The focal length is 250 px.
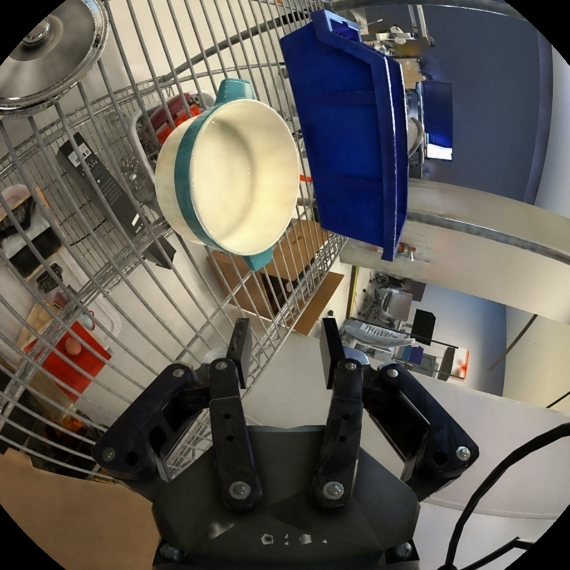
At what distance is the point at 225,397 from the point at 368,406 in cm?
6.5

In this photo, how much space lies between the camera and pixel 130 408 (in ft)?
0.245

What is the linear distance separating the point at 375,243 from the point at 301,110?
0.745ft

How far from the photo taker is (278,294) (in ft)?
3.965

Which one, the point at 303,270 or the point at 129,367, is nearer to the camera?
the point at 303,270

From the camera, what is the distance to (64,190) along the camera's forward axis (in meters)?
0.107

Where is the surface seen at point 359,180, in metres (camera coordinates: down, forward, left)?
(-0.142, 0.304, -0.100)

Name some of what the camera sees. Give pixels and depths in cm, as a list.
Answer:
- blue plastic bin (333, 85): 22.5 cm

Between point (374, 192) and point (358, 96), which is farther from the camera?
point (374, 192)

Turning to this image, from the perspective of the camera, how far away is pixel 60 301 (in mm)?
333

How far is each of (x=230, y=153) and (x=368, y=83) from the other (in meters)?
0.176

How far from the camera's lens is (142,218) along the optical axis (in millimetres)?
164

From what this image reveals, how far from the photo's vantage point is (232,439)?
68mm

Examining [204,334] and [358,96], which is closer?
[358,96]

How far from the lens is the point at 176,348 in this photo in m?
1.082

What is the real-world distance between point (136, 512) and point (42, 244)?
449mm

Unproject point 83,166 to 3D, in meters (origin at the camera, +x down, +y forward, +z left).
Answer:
(-0.079, 0.112, 0.134)

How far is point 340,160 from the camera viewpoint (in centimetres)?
30.1
